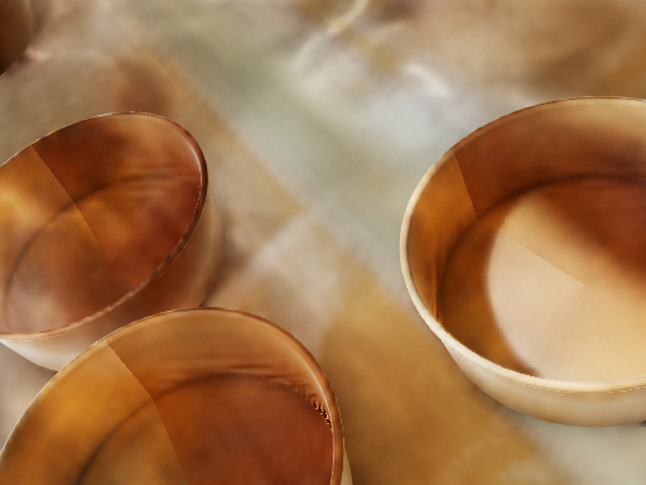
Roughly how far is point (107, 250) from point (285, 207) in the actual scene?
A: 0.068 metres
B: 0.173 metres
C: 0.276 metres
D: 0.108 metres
D
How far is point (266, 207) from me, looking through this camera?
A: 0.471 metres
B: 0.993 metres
A
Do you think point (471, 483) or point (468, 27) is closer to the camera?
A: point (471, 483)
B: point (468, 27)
A
